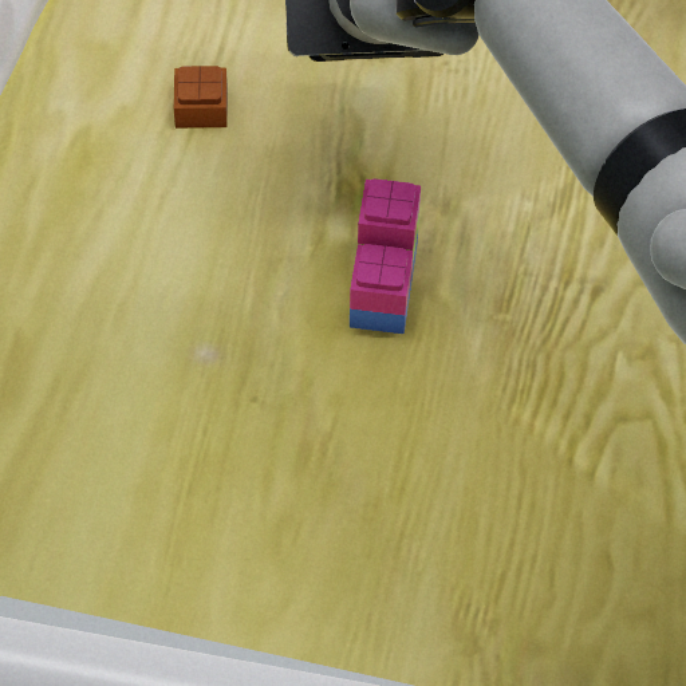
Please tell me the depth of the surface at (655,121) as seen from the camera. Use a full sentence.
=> The camera's distance to the surface at (655,121) comes out to 88.7 centimetres.
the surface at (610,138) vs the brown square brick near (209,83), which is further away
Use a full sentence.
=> From the camera's viewpoint, the farther of the surface at (610,138) and the brown square brick near (209,83) is the brown square brick near (209,83).
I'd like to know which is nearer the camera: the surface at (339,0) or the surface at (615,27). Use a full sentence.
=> In this photo, of the surface at (339,0) and the surface at (615,27), the one closer to the camera is the surface at (615,27).
